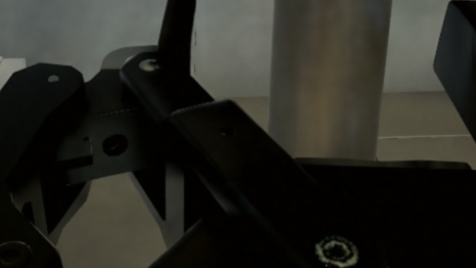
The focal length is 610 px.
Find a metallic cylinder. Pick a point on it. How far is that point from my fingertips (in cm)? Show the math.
Where the fingertips would meet: pixel (313, 19), depth ≈ 16.8 cm
Metallic cylinder: pixel (331, 59), depth ≈ 15.3 cm
Forward = object depth - fingertip depth = 15.3 - 16.8 = -1.5 cm
Right of the fingertips ≈ 0.2 cm
Down from the fingertips ≈ 1.2 cm
Distance = √(forward² + right² + down²) = √((-1.5)² + 0.2² + 1.2²) = 1.9 cm
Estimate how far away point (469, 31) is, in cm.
14.5
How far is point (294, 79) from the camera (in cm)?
15.9
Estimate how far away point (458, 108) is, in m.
0.150
